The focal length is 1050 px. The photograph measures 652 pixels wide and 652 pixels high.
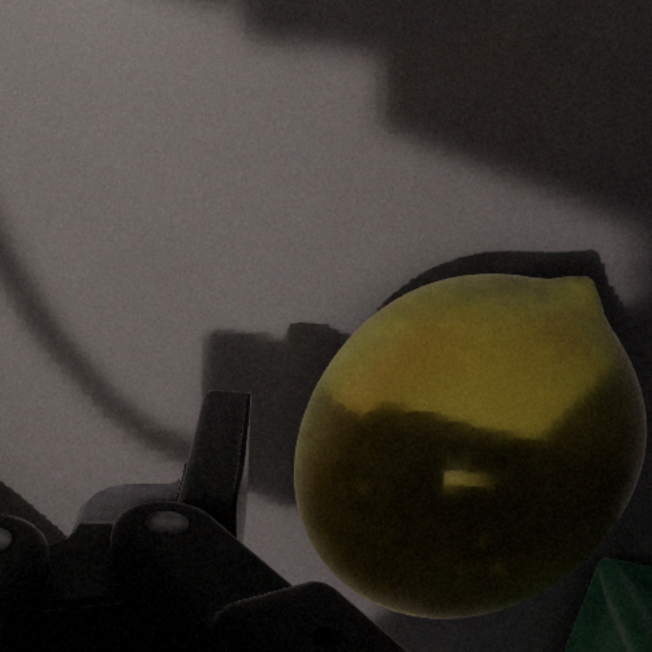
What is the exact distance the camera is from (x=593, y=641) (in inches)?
8.36

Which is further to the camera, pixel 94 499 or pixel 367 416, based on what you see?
pixel 367 416

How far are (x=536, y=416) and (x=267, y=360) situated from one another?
0.065 meters

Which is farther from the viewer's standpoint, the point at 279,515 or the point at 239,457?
the point at 279,515

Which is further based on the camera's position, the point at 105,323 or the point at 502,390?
the point at 105,323

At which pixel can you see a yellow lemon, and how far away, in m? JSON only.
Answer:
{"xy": [424, 451], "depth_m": 0.151}

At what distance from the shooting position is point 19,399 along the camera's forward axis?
203mm

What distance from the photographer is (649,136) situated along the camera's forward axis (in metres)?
0.188

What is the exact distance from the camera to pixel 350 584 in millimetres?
169

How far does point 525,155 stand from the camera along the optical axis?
0.189 meters

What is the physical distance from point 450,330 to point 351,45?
0.056m

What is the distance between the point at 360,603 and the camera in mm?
219

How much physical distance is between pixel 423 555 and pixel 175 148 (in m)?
0.083

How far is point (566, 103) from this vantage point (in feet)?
0.609

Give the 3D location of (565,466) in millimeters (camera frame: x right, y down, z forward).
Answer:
(34, 20, 151)

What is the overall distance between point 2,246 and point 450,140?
8.3 centimetres

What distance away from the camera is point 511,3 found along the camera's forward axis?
0.180 metres

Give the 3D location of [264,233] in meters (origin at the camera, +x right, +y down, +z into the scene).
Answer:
(-0.011, -0.017, 0.192)
